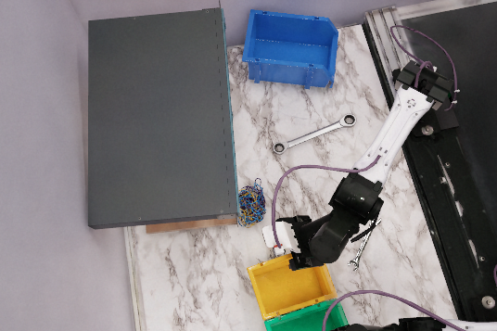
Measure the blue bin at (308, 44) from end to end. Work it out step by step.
Actual size ≈ 24.6 cm
Edge pixels: (244, 45), (336, 55)
Apparent size = sqrt((336 - 244)^2 + (55 - 45)^2) = 93 px
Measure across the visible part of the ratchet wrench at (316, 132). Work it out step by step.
Actual size ≈ 23.5 cm
Edge pixels: (272, 150), (355, 117)
Apparent size = sqrt((355 - 272)^2 + (150 - 117)^2) = 89 px
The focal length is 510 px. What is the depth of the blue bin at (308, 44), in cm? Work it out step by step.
Distance from the camera = focal length * actual size / apparent size = 510 * 24.6 / 93 = 134.9 cm
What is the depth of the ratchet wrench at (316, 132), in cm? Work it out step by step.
Distance from the camera = focal length * actual size / apparent size = 510 * 23.5 / 89 = 134.7 cm
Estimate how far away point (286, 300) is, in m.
1.193
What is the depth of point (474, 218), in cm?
124.6
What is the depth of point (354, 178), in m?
0.929
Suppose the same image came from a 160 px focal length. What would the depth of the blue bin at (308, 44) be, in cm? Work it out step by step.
Distance from the camera = focal length * actual size / apparent size = 160 * 24.6 / 93 = 42.3 cm
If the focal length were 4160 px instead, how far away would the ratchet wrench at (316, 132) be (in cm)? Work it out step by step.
Distance from the camera = focal length * actual size / apparent size = 4160 * 23.5 / 89 = 1098.4 cm
